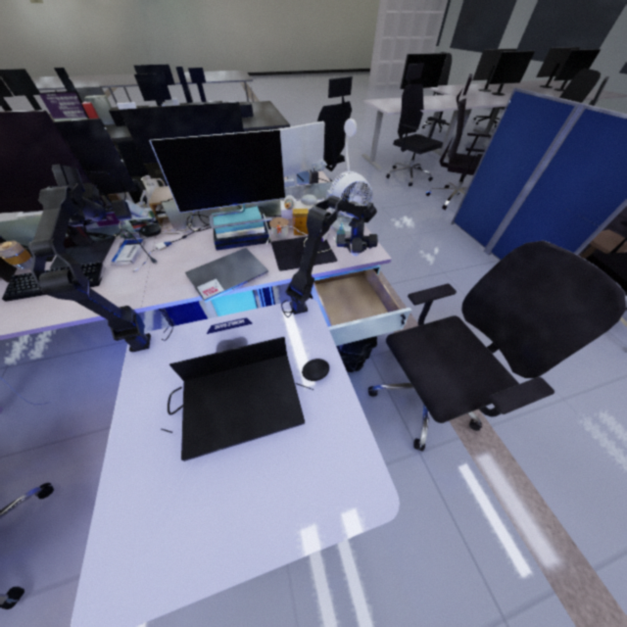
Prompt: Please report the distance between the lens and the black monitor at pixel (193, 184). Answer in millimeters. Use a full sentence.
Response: Measured from the camera, the black monitor at pixel (193, 184) is 1149mm away.

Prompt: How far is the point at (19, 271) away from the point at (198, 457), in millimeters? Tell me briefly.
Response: Straight-line distance, the point at (19, 271) to the point at (198, 457): 1334mm.

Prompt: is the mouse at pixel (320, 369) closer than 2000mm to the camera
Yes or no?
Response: yes

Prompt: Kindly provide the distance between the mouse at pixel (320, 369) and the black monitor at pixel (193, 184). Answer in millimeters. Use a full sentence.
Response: The distance separating the mouse at pixel (320, 369) and the black monitor at pixel (193, 184) is roughly 1013mm.

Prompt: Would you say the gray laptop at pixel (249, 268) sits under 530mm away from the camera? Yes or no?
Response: no

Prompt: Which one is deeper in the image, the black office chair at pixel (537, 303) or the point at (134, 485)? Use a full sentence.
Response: When the point at (134, 485) and the black office chair at pixel (537, 303) are compared by camera distance, the farther is the black office chair at pixel (537, 303).

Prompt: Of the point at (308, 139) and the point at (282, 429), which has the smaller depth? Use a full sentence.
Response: Comparing the point at (308, 139) and the point at (282, 429), the smaller distance from the camera belongs to the point at (282, 429).

